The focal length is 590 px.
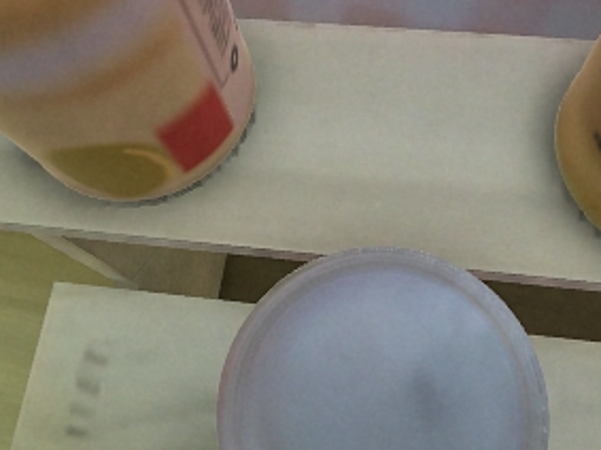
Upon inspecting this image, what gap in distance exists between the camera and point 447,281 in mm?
111

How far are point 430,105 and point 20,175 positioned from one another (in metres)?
0.113

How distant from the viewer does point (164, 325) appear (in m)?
0.212

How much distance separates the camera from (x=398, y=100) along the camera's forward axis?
0.527 feet

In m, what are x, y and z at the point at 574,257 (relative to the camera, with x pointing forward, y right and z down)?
(0.140, 0.067, 0.008)

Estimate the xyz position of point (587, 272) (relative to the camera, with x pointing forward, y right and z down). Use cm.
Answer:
(13.8, 7.0, 1.2)

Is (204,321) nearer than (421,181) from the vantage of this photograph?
No

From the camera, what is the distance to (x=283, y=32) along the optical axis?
17.3 centimetres

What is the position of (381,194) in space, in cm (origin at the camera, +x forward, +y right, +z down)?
(15.2, 2.1, -0.8)

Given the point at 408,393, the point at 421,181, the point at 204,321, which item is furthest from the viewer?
the point at 204,321

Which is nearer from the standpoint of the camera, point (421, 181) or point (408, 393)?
point (408, 393)

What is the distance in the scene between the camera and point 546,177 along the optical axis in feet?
0.485

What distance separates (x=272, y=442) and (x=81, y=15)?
0.260 ft

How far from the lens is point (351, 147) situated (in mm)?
158

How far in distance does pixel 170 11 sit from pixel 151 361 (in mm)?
133

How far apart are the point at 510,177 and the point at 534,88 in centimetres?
2.8

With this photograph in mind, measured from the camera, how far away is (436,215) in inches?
5.84

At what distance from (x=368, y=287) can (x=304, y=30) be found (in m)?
0.090

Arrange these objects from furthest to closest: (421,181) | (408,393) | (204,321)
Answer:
(204,321)
(421,181)
(408,393)

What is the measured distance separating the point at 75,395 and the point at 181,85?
130 millimetres

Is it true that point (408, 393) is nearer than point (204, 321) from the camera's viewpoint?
Yes

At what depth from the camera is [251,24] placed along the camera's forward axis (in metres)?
0.175

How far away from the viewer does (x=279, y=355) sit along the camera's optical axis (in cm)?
11.2
